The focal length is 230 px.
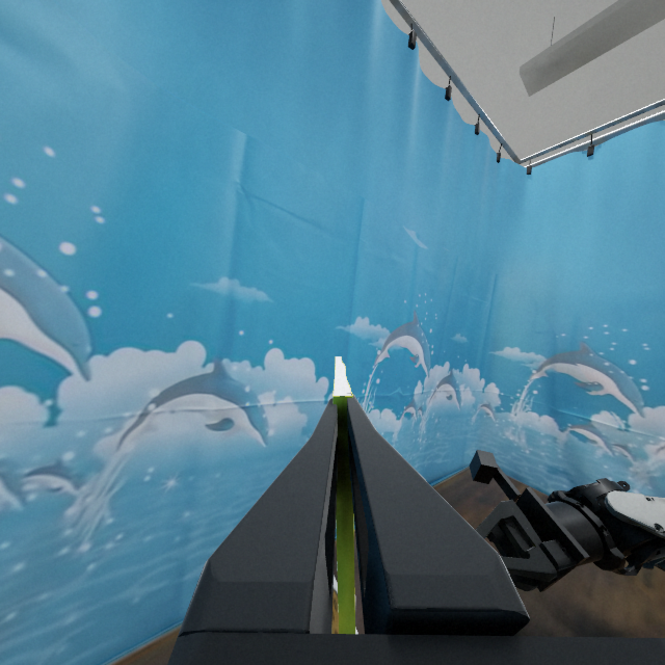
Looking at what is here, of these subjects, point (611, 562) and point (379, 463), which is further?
point (611, 562)

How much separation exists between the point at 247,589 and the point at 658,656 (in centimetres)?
5.5

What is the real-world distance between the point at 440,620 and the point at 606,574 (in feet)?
2.30

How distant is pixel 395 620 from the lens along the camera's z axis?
0.03 metres

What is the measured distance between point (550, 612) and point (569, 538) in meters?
0.22

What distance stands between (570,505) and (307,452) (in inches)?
16.67

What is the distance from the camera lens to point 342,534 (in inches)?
4.01

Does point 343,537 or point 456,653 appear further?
point 343,537

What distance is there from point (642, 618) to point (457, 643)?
0.65m

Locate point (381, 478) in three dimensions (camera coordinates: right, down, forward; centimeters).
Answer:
(1.1, 3.4, 5.4)

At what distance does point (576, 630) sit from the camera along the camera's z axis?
1.036 ft

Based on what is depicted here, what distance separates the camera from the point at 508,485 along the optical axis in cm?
32.7

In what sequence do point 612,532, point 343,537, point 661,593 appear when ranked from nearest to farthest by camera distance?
point 343,537
point 612,532
point 661,593

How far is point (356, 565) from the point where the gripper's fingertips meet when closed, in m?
0.42

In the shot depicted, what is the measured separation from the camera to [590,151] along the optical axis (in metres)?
0.61

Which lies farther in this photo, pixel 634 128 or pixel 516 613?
pixel 634 128

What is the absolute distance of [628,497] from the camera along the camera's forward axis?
0.28 m

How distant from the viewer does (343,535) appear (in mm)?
102

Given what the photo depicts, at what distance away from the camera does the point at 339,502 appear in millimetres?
102

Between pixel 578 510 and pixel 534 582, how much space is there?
0.10 m

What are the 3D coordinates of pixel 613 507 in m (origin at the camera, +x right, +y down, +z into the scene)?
(0.335, 0.209, 0.278)

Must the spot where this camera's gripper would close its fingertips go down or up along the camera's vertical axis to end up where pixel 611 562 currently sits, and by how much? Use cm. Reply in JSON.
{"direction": "down", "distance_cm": 22.0}

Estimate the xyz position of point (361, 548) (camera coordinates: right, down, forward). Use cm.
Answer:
(0.9, 7.0, 7.6)

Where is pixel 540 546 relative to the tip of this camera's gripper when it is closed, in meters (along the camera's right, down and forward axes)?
(0.219, 0.194, 0.137)

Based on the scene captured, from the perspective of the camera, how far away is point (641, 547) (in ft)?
0.88

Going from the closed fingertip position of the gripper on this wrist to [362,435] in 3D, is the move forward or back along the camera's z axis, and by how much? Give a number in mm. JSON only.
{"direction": "back", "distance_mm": 41}

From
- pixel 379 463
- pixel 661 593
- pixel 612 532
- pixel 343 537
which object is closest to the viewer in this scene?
pixel 379 463
